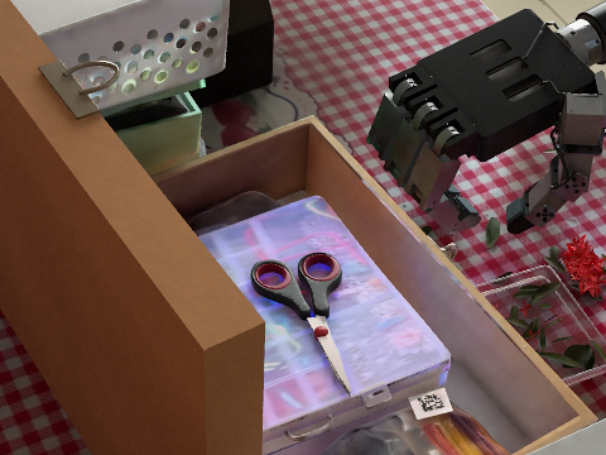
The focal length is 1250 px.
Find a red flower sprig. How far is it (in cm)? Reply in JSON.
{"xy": [585, 260], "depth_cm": 109.6}
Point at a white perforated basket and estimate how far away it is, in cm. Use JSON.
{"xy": [136, 14], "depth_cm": 86.6}
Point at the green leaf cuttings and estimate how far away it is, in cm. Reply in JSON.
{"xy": [580, 353], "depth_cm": 104.8}
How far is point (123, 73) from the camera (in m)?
0.889
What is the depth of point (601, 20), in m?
1.086
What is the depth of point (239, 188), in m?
1.000
